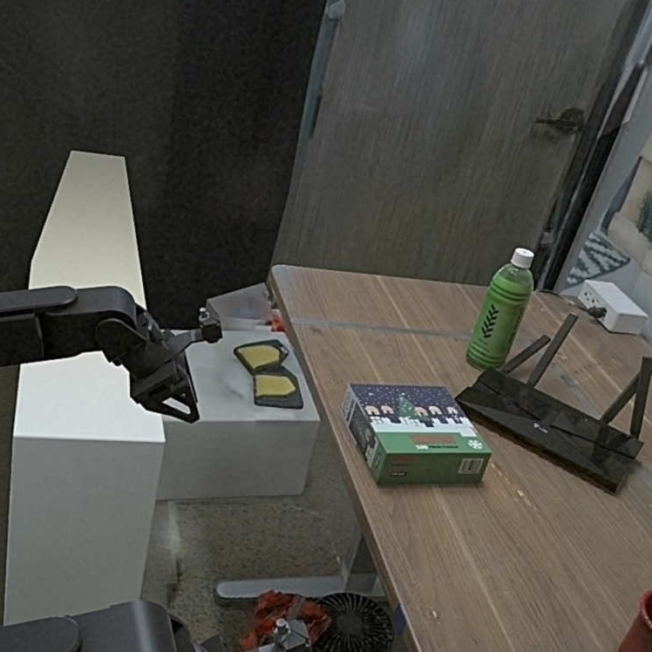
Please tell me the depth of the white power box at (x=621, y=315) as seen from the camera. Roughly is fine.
1.7 m

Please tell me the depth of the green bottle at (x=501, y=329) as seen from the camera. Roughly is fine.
1.4 m

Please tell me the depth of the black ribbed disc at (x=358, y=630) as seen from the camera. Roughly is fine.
1.9 m

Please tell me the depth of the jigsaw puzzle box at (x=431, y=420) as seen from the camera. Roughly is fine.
1.2 m

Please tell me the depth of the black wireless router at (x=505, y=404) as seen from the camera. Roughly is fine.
1.3 m

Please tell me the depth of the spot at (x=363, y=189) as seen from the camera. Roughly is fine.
3.0 m

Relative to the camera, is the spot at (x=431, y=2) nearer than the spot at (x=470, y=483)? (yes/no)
no

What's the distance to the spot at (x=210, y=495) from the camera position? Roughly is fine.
2.3 m

